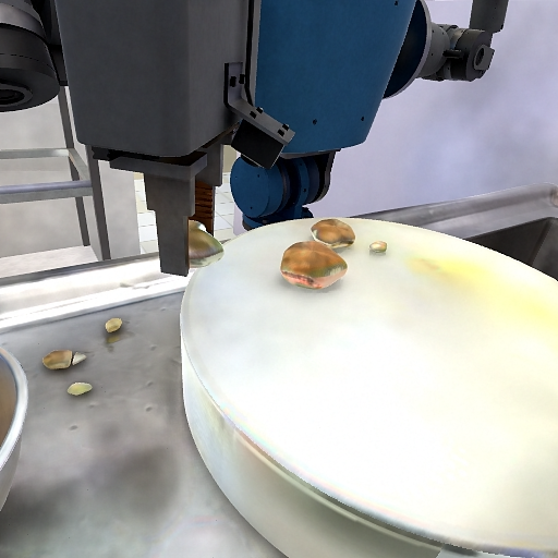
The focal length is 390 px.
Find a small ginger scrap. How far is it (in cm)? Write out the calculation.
Location: (58, 359)
Edge pixels: (42, 359), (70, 359)
Size in the image = 70 - 42 = 28 px
Real size ≈ 2.3 cm
Distance from the camera = focal length × real size / size in the image = 390 × 2.3 / 28 = 32.0 cm
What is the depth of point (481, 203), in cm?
77.2
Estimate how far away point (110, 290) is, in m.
0.423
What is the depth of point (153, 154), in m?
0.150
